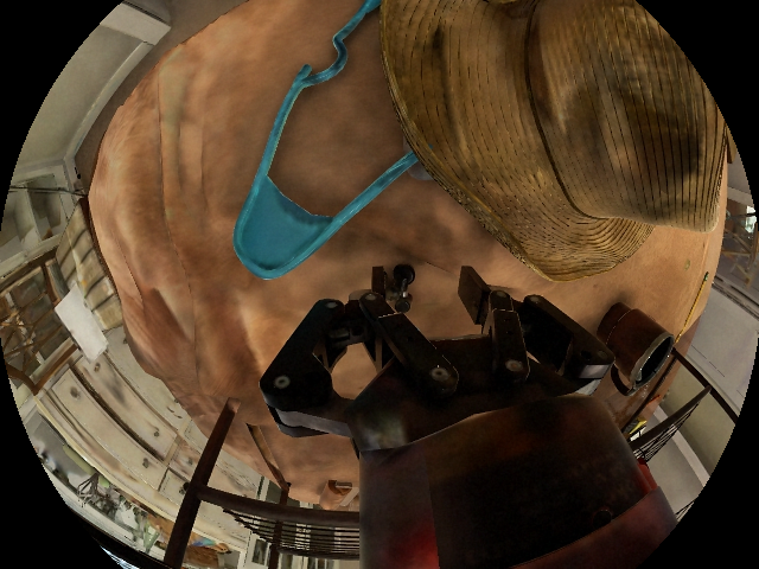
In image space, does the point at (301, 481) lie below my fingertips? Yes.
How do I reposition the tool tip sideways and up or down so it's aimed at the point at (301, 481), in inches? 6.4 inches left and 15.5 inches down.
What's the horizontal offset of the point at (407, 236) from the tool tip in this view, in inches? 0.3 inches left to line up with the point at (407, 236).
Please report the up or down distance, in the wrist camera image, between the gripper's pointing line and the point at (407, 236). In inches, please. You need 0.9 inches up.
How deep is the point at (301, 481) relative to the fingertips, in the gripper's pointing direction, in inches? It's 0.4 inches.
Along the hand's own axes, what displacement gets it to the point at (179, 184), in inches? I'd say 7.6 inches left, 2.9 inches up and 1.4 inches forward.
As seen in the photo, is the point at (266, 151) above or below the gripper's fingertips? In the photo, the point at (266, 151) is above the gripper's fingertips.
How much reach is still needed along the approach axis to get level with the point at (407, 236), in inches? The point at (407, 236): 0.7 inches.
